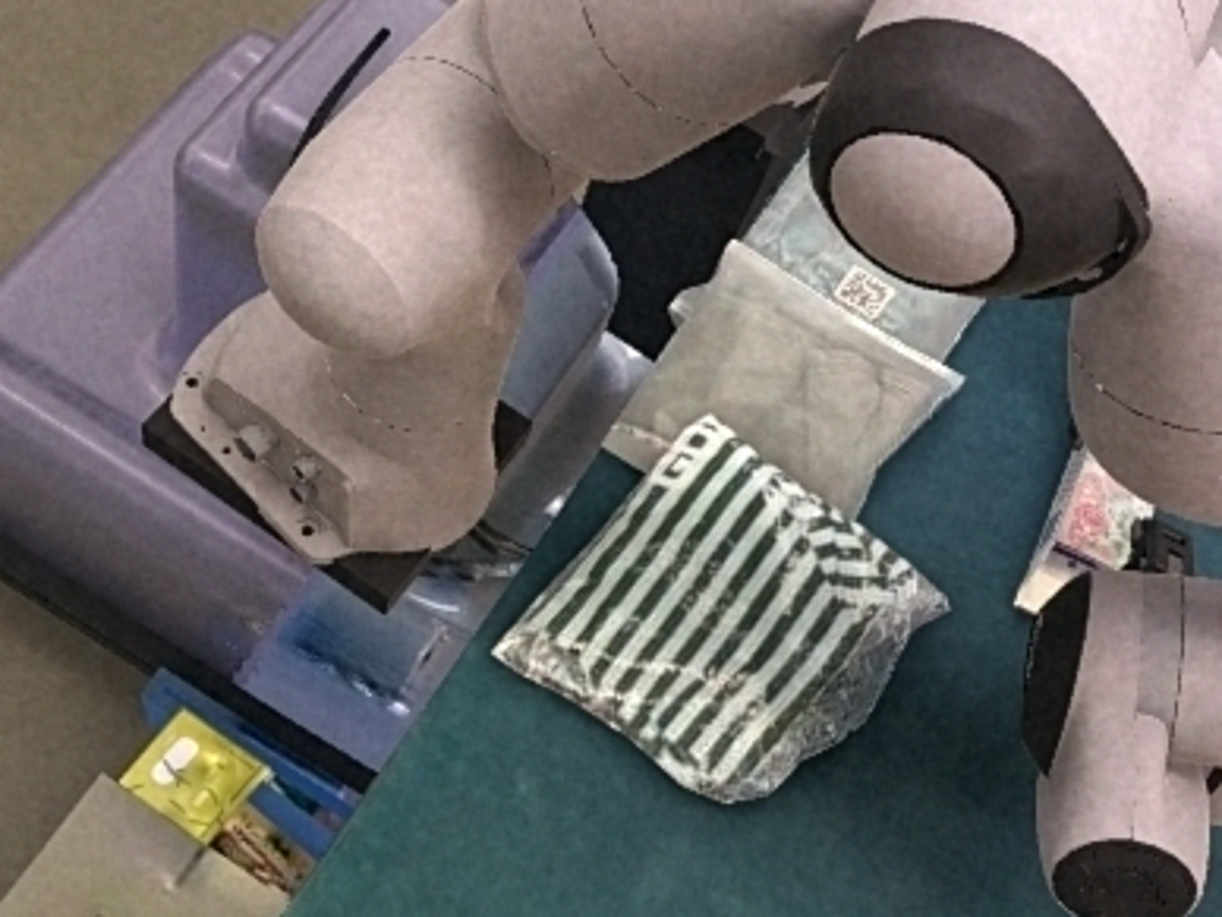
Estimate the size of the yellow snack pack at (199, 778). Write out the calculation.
Physical size ≈ 10.3 cm
Opposite edges: (151, 742), (238, 807)
Apparent size = √((238 − 151)² + (807 − 742)²) = 109 px
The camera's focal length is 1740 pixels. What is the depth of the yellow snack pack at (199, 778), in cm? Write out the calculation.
Distance from the camera = focal length × physical size / apparent size = 1740 × 10.3 / 109 = 164.4 cm
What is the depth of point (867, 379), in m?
1.25
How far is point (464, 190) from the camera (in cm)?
81.2
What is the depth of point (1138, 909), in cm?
87.8
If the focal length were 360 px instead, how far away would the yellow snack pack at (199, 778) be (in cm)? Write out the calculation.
Distance from the camera = focal length × physical size / apparent size = 360 × 10.3 / 109 = 34.0 cm
